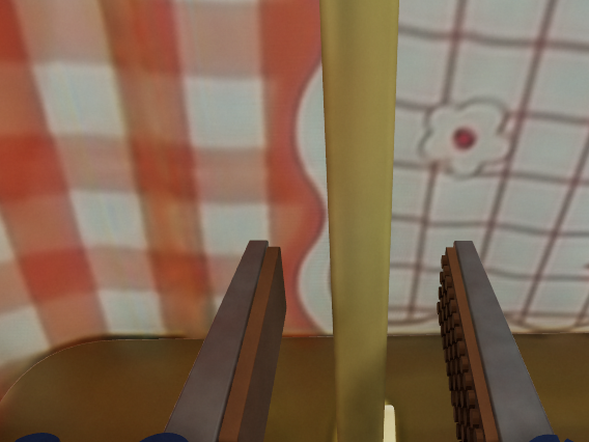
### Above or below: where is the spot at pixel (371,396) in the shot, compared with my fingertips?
Below.

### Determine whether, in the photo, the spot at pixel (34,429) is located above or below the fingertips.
Below.

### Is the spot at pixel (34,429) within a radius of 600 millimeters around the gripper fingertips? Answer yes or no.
Yes.

